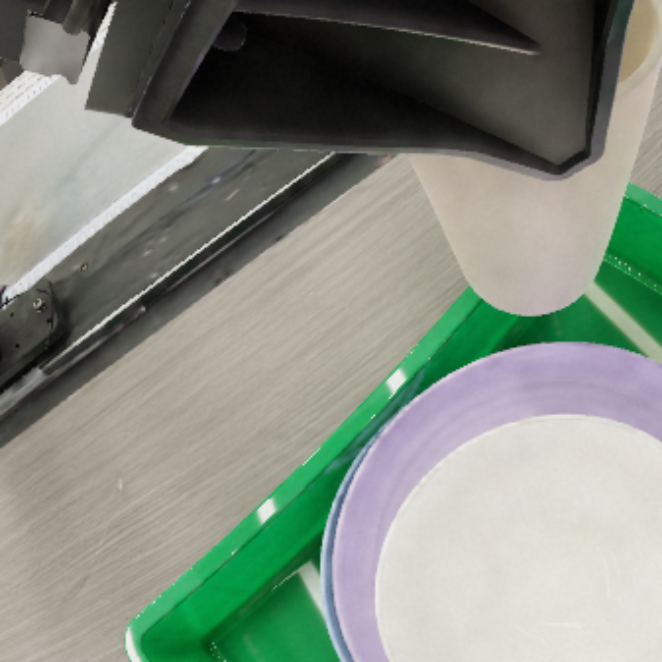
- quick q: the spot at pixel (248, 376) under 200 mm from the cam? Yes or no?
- No.
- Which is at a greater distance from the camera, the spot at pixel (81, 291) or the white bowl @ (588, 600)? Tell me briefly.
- The spot at pixel (81, 291), I'd say.
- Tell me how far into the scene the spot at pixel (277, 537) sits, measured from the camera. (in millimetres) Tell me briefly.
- The camera is 293 mm from the spot at pixel (277, 537).
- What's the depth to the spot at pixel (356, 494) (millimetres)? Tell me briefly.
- It's 278 mm away.
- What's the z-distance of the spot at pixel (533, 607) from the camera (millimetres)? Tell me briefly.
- About 222 mm from the camera.
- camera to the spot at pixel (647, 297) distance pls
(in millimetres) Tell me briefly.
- Around 314 mm.
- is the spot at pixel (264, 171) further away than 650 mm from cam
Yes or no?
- No.
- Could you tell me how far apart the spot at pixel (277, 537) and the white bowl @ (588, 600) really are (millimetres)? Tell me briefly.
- Approximately 156 mm.
